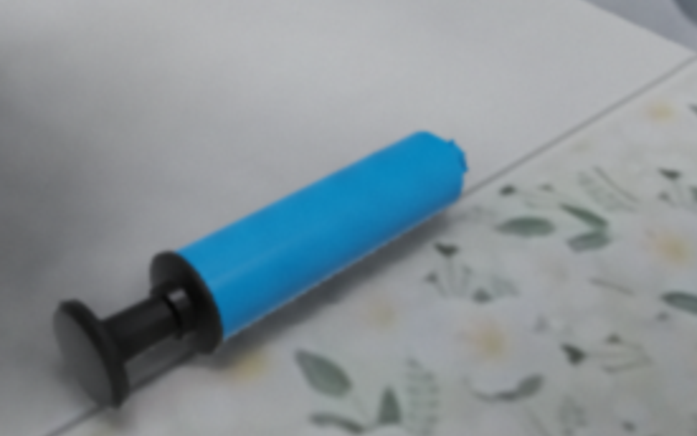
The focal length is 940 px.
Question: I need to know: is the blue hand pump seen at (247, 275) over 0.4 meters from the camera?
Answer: no

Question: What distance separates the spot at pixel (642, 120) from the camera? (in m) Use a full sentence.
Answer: The spot at pixel (642, 120) has a depth from the camera of 0.400 meters.

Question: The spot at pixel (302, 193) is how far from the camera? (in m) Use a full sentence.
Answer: The depth at the spot at pixel (302, 193) is 0.298 meters.

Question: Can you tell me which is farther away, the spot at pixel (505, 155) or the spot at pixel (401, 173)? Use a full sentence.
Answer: Of the spot at pixel (505, 155) and the spot at pixel (401, 173), the one sitting further away is the spot at pixel (505, 155).

